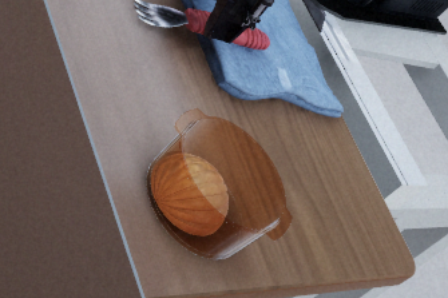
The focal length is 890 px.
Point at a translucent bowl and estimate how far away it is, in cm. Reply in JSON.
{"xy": [258, 191], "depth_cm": 58.4}
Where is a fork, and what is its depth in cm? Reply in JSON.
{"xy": [193, 20], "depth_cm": 66.7}
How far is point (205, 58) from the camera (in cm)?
68.2
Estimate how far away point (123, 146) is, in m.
0.553
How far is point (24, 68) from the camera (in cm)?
37.3
